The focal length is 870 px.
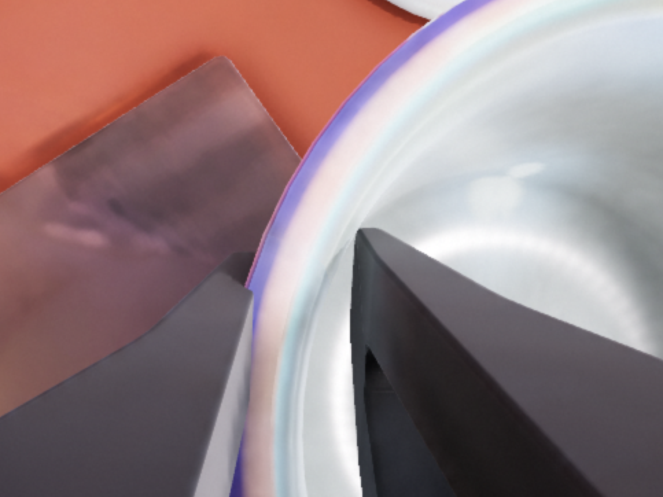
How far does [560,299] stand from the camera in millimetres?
155

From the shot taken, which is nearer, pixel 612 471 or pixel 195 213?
pixel 612 471

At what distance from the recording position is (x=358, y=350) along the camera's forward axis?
0.093 metres

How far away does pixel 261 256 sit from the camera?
0.256ft

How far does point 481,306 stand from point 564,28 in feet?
0.134

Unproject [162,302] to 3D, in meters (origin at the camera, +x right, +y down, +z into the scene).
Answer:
(-0.041, 0.013, 0.208)

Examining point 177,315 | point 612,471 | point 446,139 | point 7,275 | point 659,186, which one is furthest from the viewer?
point 7,275

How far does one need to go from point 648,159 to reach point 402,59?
64 mm

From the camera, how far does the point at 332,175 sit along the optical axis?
80mm

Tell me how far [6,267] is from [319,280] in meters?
0.144

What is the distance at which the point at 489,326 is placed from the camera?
5.7 centimetres

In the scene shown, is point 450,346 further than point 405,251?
No

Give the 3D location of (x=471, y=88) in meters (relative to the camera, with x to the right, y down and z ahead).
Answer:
(0.014, -0.016, 0.090)

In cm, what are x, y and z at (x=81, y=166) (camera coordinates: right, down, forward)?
(-6.2, -2.0, 21.1)

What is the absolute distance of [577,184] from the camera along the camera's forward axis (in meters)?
0.151

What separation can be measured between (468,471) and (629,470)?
0.016 meters

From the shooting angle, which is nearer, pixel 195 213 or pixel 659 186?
pixel 659 186

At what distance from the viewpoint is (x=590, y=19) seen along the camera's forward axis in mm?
90

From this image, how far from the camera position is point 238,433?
64 millimetres

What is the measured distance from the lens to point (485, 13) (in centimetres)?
8.5

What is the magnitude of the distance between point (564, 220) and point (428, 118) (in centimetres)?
7.6

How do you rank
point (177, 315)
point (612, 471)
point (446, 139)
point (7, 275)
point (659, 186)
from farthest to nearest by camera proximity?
1. point (7, 275)
2. point (659, 186)
3. point (446, 139)
4. point (177, 315)
5. point (612, 471)
